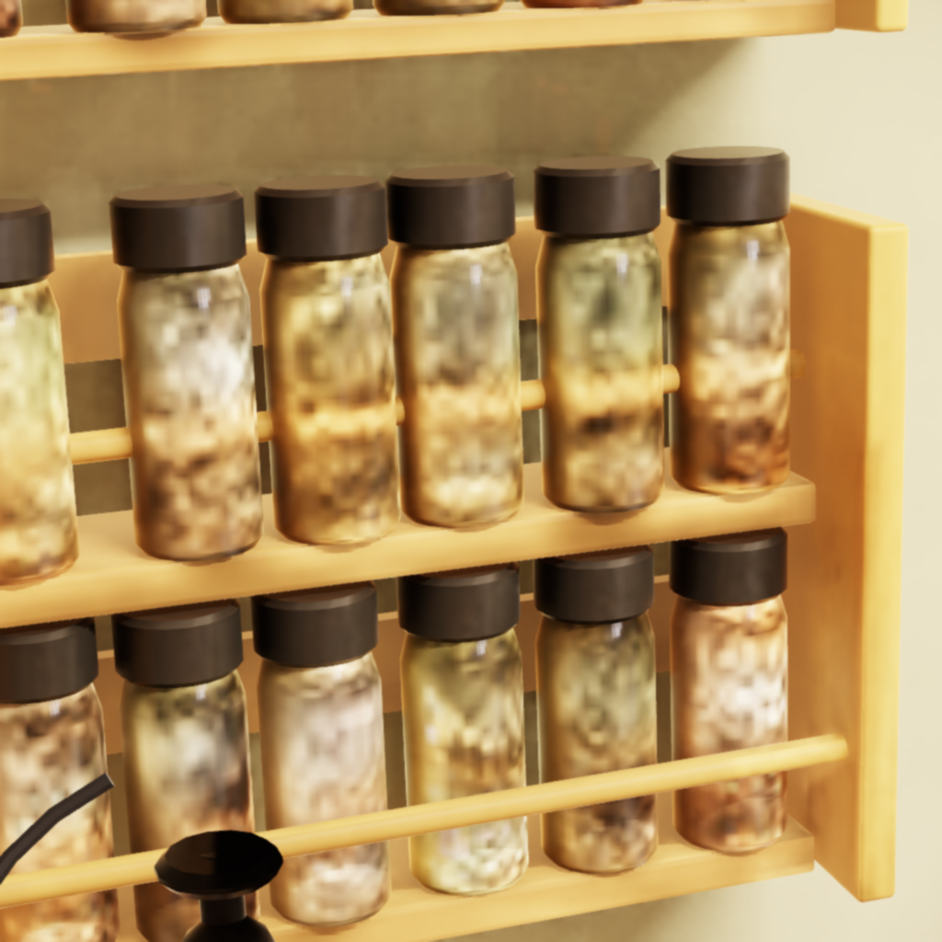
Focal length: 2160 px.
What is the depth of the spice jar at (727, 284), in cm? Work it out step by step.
Physical size ≈ 11.4 cm
Opposite edges: (727, 146), (727, 494)
Apparent size = 494 - 146 = 348 px
Depth = focal length × physical size / apparent size = 2160 × 11.4 / 348 = 70.8 cm
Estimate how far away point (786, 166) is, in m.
0.703
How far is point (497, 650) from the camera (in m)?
0.712
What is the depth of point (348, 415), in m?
0.670
